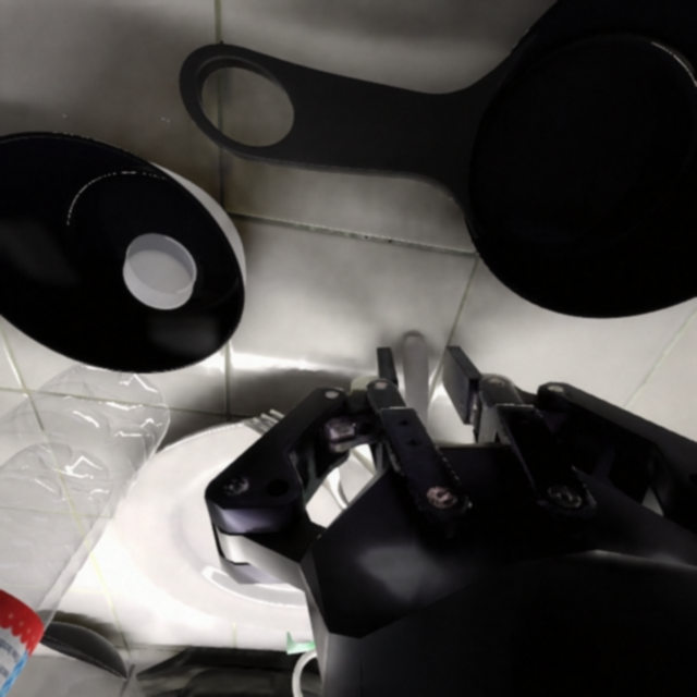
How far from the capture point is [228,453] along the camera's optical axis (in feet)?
0.61

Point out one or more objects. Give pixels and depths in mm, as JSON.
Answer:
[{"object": "black spoon", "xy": [87, 646], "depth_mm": 308}, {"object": "bottle cap", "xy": [161, 264], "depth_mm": 144}, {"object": "black measuring cup", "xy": [563, 199], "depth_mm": 124}]

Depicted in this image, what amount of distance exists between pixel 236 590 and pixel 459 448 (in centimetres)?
26.5

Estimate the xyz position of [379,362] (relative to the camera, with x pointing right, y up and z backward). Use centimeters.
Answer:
(1.4, -0.6, -15.2)

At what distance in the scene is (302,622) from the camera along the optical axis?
281mm

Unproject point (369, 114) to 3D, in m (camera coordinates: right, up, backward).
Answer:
(0.005, 0.060, -0.087)

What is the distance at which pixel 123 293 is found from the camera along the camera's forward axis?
15.8 cm

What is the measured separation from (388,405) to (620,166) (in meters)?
0.12

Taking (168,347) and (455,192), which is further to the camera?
(168,347)

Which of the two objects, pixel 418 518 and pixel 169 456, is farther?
pixel 169 456

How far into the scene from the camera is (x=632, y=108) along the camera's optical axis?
110mm

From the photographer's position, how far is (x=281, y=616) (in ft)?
0.92

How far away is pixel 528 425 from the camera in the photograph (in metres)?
0.09

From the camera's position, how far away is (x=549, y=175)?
120mm

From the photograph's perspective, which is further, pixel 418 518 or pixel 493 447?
pixel 493 447

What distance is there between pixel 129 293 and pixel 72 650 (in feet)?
1.35

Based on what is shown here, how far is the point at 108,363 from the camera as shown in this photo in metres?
0.14

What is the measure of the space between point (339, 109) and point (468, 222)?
0.05 meters
